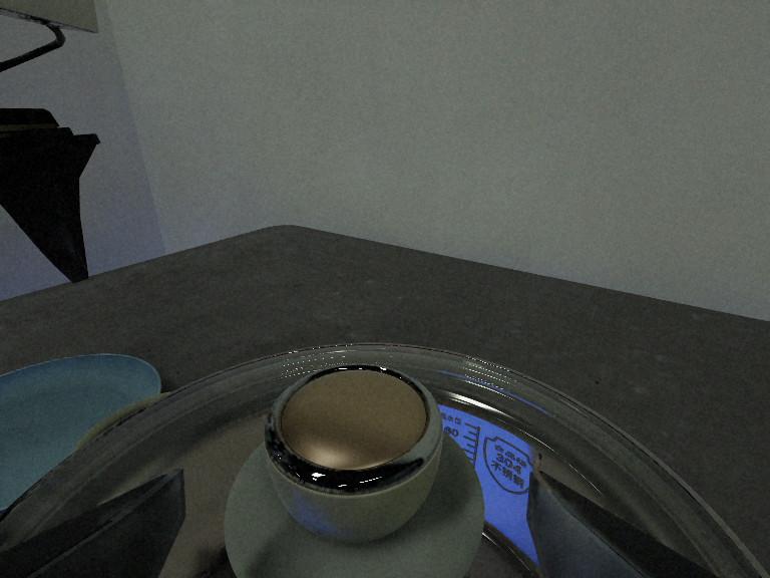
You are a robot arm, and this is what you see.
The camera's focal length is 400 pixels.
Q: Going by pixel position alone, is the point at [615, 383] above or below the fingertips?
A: Above
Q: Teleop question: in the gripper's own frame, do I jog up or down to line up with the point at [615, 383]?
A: down
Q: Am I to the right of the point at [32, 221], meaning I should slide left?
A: Yes
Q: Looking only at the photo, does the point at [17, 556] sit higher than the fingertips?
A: No
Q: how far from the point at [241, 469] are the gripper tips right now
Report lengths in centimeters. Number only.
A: 5
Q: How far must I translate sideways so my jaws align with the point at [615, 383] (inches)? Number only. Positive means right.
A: 10
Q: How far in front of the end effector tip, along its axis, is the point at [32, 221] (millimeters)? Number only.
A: 154
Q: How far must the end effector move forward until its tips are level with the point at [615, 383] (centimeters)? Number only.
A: 33
